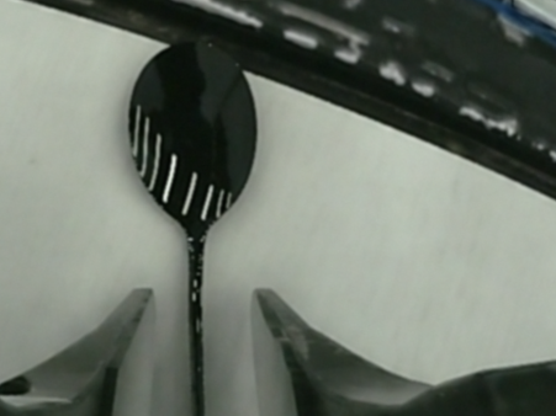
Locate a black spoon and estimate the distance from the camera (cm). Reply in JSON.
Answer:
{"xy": [171, 131], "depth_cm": 16.2}

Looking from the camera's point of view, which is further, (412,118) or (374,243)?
(412,118)

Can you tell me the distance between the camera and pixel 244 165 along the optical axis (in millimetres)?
161

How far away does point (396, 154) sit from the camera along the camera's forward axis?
0.18 metres

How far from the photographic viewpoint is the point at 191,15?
0.17 meters

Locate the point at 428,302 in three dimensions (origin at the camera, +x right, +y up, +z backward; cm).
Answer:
(5.1, -3.2, -17.6)

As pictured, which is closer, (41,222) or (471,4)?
(41,222)

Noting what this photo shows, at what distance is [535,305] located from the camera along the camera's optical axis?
183 millimetres

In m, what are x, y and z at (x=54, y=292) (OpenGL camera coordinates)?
(-0.069, -0.027, -0.156)

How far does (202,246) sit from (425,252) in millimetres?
75

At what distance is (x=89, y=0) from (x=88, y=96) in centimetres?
4.4

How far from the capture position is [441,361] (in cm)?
17.5

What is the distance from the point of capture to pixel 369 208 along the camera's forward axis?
6.91 inches

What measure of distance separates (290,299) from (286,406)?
0.08 metres

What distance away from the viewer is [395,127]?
19.3 cm

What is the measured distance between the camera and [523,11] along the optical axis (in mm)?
188

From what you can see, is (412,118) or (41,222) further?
(412,118)

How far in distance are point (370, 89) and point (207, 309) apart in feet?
0.31
